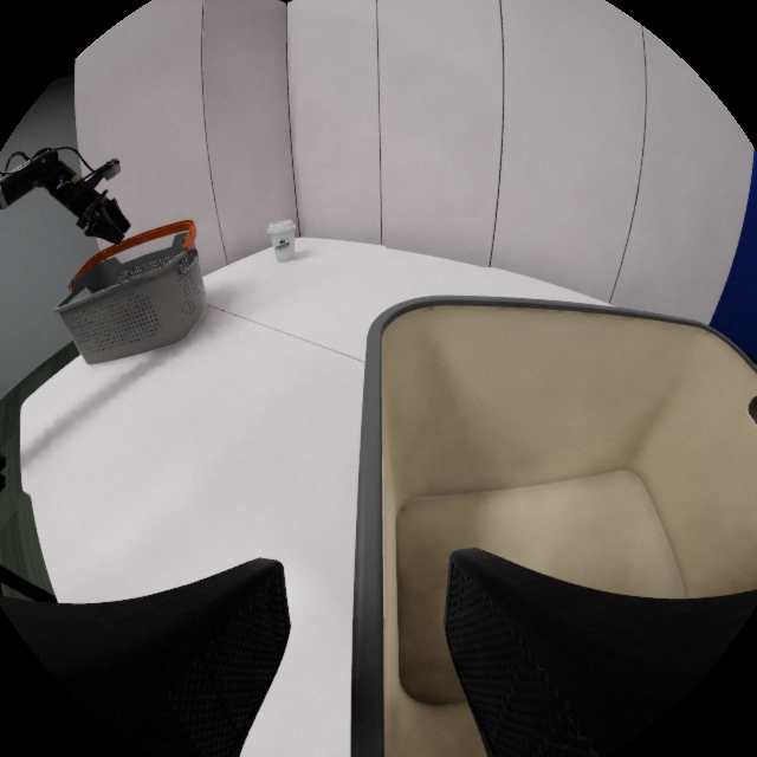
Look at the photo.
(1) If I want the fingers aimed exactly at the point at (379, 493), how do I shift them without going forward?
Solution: right 0.3 centimeters and up 1.8 centimeters
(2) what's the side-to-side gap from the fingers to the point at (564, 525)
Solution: right 19.8 centimeters
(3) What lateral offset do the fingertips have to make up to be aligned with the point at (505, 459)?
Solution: right 12.2 centimeters
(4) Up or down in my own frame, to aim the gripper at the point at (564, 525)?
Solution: down
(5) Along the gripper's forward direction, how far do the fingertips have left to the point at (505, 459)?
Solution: approx. 20.9 centimeters
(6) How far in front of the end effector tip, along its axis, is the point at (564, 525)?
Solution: approx. 20.8 centimeters
